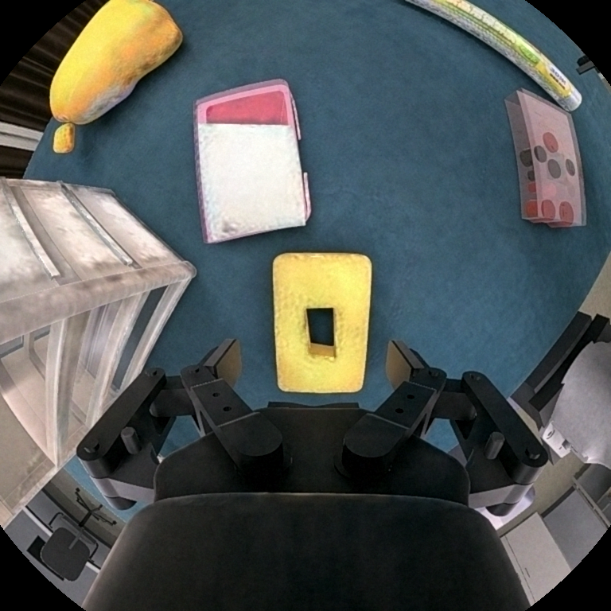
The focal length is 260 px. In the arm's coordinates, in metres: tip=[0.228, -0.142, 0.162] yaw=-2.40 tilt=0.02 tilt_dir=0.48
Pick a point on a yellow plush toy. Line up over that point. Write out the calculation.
Yellow plush toy: at (107, 91)
Going straight down, the gripper lands at: (315, 319)
Offset right in the image ≈ -0.186 m
Offset up in the image ≈ 0.220 m
Image right, in the arm's axes = (cos(yaw), sin(yaw)) = (cos(-2.40), sin(-2.40)) = (-0.737, -0.675)
Image up, in the arm's axes = (-sin(yaw), cos(yaw)) = (0.675, -0.737)
Move = offset right * image right + offset up * image up = -0.186 * (-0.737, -0.675) + 0.220 * (0.675, -0.737) = (0.286, -0.037) m
New position = tip + move = (0.228, -0.142) + (0.286, -0.037) = (0.514, -0.179) m
Distance to move = sqrt(0.286^2 + (-0.037)^2) = 0.288 m
Already lined up (within 0.02 m)? 0.288 >= 0.02, so no
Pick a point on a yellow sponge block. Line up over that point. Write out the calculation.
Yellow sponge block: at (295, 359)
Going straight down, the gripper lands at: (315, 319)
Offset right in the image ≈ -0.015 m
Offset up in the image ≈ -0.025 m
Image right, in the arm's axes = (cos(yaw), sin(yaw)) = (cos(-2.40), sin(-2.40)) = (-0.737, -0.675)
Image up, in the arm's axes = (-sin(yaw), cos(yaw)) = (0.675, -0.737)
Move = offset right * image right + offset up * image up = -0.015 * (-0.737, -0.675) + (-0.025) * (0.675, -0.737) = (-0.006, 0.029) m
New position = tip + move = (0.228, -0.142) + (-0.006, 0.029) = (0.222, -0.113) m
Distance to move = sqrt((-0.006)^2 + 0.029^2) = 0.030 m
Already lined up (within 0.02 m)? 0.030 >= 0.02, so no
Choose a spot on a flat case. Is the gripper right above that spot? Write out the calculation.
Flat case: at (242, 202)
Going straight down, the gripper lands at: (315, 319)
Offset right in the image ≈ -0.053 m
Offset up in the image ≈ 0.093 m
Image right, in the arm's axes = (cos(yaw), sin(yaw)) = (cos(-2.40), sin(-2.40)) = (-0.737, -0.675)
Image up, in the arm's axes = (-sin(yaw), cos(yaw)) = (0.675, -0.737)
Move = offset right * image right + offset up * image up = -0.053 * (-0.737, -0.675) + 0.093 * (0.675, -0.737) = (0.102, -0.033) m
New position = tip + move = (0.228, -0.142) + (0.102, -0.033) = (0.330, -0.175) m
Distance to move = sqrt(0.102^2 + (-0.033)^2) = 0.107 m
Lined up (within 0.02 m)? 0.107 >= 0.02, so no
